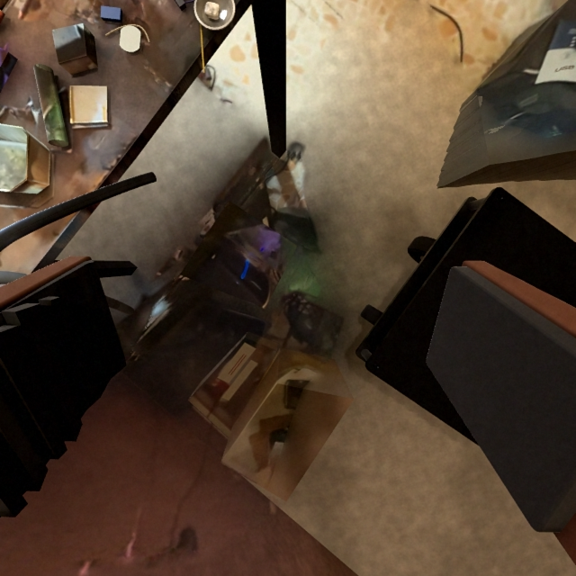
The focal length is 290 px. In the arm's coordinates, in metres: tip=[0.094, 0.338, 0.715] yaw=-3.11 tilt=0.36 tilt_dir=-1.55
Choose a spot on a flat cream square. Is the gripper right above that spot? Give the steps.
Flat cream square: pixel (81, 111)
Where the gripper would land: (285, 266)
Gap right in the picture: about -0.199 m
Gap up in the picture: about 0.156 m
Picture right, in the arm's axes = (cos(yaw), sin(yaw)) = (cos(-3.11), sin(-3.11)) = (-1.000, -0.032)
Picture up, in the arm's axes = (-sin(yaw), cos(yaw)) = (0.032, -1.000)
Move = gap right * picture right + gap up * picture up = -0.199 * (-1.000, -0.032) + 0.156 * (0.032, -1.000) = (0.204, -0.150) m
Target = tip + move = (0.094, 0.338) + (0.204, -0.150) = (0.298, 0.188) m
Distance to move = sqrt(0.204^2 + (-0.150)^2) = 0.253 m
Lined up (within 0.02 m)? 0.253 >= 0.02, so no
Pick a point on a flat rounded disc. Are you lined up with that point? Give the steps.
Flat rounded disc: pixel (129, 42)
Where the gripper would land: (285, 266)
Gap right in the picture: about -0.150 m
Gap up in the picture: about 0.219 m
Picture right, in the arm's axes = (cos(yaw), sin(yaw)) = (cos(-3.11), sin(-3.11)) = (-1.000, -0.032)
Picture up, in the arm's axes = (-sin(yaw), cos(yaw)) = (0.032, -1.000)
Move = gap right * picture right + gap up * picture up = -0.150 * (-1.000, -0.032) + 0.219 * (0.032, -1.000) = (0.157, -0.214) m
Target = tip + move = (0.094, 0.338) + (0.157, -0.214) = (0.251, 0.124) m
Distance to move = sqrt(0.157^2 + (-0.214)^2) = 0.265 m
Lined up (within 0.02 m)? 0.265 >= 0.02, so no
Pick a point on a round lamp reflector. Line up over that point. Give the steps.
Round lamp reflector: pixel (220, 10)
Where the gripper would land: (285, 266)
Gap right in the picture: about -0.063 m
Gap up in the picture: about 0.249 m
Picture right, in the arm's axes = (cos(yaw), sin(yaw)) = (cos(-3.11), sin(-3.11)) = (-1.000, -0.032)
Picture up, in the arm's axes = (-sin(yaw), cos(yaw)) = (0.032, -1.000)
Move = gap right * picture right + gap up * picture up = -0.063 * (-1.000, -0.032) + 0.249 * (0.032, -1.000) = (0.071, -0.247) m
Target = tip + move = (0.094, 0.338) + (0.071, -0.247) = (0.165, 0.091) m
Distance to move = sqrt(0.071^2 + (-0.247)^2) = 0.257 m
Lined up to begin with (within 0.02 m)? 0.257 >= 0.02, so no
